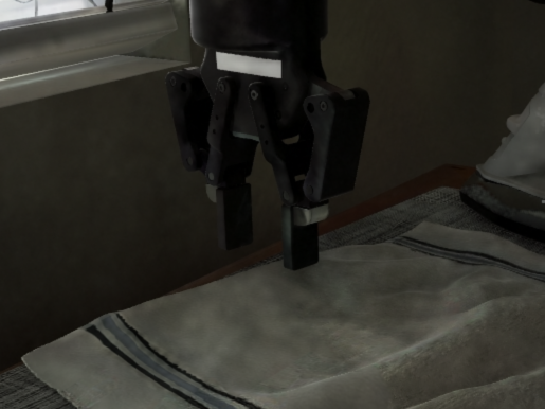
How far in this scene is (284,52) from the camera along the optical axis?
2.030 ft

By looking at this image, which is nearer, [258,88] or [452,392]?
[452,392]

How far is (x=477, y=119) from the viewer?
3.778 ft

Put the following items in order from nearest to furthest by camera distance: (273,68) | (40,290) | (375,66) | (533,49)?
(273,68), (40,290), (375,66), (533,49)

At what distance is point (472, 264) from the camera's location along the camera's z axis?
701 mm

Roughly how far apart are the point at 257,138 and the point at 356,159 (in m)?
0.06

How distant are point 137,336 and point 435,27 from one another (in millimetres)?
556

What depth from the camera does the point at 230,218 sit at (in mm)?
689

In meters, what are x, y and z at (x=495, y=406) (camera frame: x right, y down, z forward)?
(0.097, 0.088, 0.515)

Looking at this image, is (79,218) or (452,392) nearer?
(452,392)

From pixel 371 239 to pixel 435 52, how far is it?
353 millimetres

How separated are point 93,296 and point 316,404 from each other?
280mm

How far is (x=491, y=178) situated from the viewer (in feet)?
2.60

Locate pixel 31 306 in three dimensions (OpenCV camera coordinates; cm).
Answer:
(-14.6, 6.2, 72.2)

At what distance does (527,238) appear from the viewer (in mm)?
762

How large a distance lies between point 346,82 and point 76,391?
470mm

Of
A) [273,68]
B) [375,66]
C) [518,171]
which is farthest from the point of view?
[375,66]

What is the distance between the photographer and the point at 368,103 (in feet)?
2.01

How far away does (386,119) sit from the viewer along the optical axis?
101.8 centimetres

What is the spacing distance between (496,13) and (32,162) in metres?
0.59

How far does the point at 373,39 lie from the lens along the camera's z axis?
3.223ft

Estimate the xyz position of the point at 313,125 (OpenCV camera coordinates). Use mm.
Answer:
(21, -41, 611)

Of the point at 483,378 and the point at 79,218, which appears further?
the point at 79,218
